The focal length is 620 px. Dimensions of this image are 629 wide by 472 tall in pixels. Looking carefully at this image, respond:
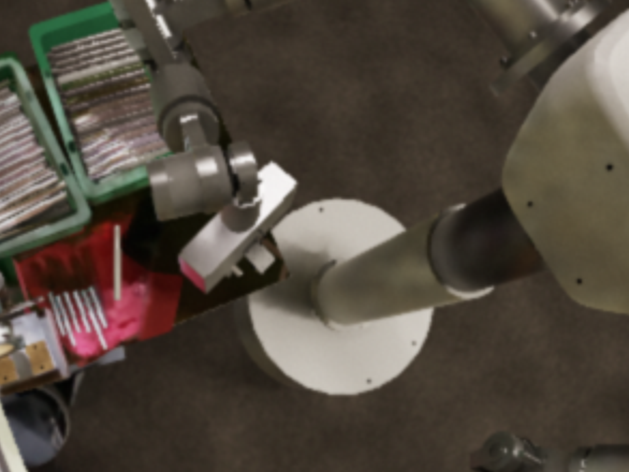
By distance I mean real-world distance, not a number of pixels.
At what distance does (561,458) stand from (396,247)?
481mm

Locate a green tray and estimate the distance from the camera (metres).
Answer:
[86, 24], 0.922 metres

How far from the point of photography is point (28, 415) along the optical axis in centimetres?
142.9

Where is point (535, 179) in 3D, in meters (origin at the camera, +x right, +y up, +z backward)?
(0.248, 0.058, -0.660)

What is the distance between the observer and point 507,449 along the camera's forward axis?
0.882 m

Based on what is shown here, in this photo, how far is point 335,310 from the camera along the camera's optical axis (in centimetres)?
146.8

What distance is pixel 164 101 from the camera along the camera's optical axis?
65.4 centimetres

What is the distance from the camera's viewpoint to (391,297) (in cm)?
118.0

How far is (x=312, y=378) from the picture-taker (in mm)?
1521

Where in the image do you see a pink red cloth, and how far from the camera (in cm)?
(151, 301), 98.9 cm

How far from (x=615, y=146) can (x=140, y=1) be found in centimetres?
56.2

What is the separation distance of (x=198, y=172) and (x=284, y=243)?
1020 mm

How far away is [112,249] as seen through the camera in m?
0.984

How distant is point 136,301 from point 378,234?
0.825 meters

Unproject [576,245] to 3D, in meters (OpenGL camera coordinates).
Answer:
(0.298, -0.016, -0.661)

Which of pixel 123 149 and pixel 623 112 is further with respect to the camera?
pixel 123 149

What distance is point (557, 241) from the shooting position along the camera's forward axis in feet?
2.251
